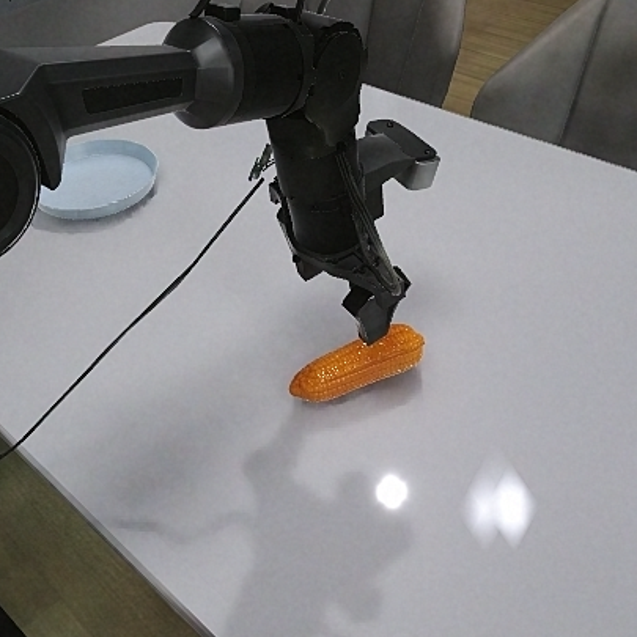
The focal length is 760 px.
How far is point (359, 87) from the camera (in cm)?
46.9
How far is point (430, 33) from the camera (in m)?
1.294
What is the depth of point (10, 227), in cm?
30.0
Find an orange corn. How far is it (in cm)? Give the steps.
Pixel: (389, 357)
Edges: (292, 394), (422, 336)
Size in pixels = √((422 - 292)² + (394 - 336)²) = 142 px
True size ≈ 13.1 cm
Distance = focal length · true size / size in pixels = 760 · 13.1 / 142 = 70.1 cm
